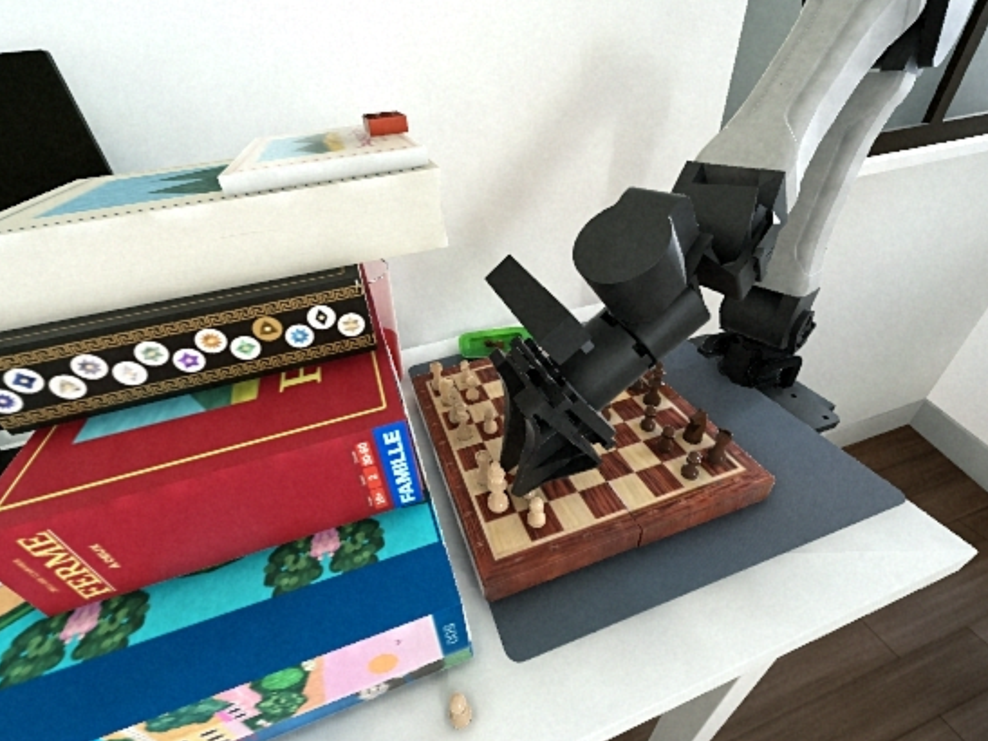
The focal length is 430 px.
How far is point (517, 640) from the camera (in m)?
0.324
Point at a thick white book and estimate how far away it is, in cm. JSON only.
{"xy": [228, 235], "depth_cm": 21.9}
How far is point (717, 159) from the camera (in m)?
0.305
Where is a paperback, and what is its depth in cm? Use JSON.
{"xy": [259, 163], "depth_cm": 23.7}
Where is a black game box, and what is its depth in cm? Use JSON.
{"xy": [257, 346], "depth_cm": 23.6}
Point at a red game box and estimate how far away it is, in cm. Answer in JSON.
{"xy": [232, 459], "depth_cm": 19.7}
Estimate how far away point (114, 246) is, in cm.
20.7
